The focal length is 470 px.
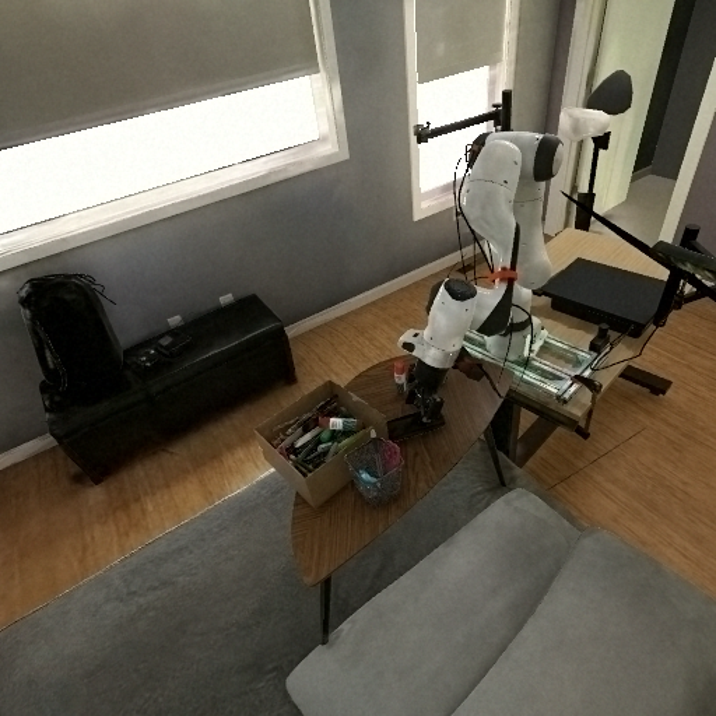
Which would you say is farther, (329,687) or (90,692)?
(90,692)

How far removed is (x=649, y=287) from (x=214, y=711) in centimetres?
186.4

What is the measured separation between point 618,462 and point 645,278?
87.2 centimetres

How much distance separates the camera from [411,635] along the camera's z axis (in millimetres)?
1107

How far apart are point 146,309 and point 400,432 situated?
1.938m

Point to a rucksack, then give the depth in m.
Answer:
[77,351], 2.187 m

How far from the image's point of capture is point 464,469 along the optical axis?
1.639m

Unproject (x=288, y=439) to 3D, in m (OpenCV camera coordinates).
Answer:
(-0.164, 0.194, 1.117)

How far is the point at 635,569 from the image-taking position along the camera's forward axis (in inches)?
41.05

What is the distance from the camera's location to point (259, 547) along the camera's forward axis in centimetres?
150.1

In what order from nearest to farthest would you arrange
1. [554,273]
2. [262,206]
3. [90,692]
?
1. [90,692]
2. [554,273]
3. [262,206]

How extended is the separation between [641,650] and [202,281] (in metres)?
2.447

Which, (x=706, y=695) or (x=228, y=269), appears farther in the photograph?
(x=228, y=269)

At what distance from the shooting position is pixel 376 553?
1.430 meters

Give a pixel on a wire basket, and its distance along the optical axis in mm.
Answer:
[395, 490], 1037 mm

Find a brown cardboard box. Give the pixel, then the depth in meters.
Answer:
(327,477), 1.006 meters

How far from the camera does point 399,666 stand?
1.067m

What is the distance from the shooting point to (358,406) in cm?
114.4

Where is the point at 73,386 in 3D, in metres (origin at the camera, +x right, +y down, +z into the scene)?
(-1.354, 0.136, 2.244)

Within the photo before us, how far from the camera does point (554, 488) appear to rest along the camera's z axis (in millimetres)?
2068
